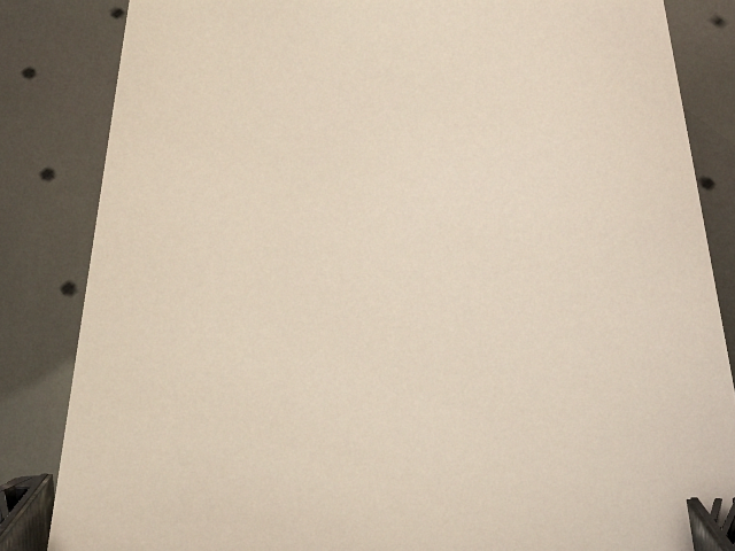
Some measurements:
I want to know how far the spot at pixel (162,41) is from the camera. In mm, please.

154 millimetres

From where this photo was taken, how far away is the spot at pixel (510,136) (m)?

0.145 metres

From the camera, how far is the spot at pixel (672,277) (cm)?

13.4 centimetres

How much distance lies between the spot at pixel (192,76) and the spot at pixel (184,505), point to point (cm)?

7.6 centimetres

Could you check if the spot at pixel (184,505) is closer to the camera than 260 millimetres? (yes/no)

Yes

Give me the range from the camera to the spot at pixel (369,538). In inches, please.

4.6 inches

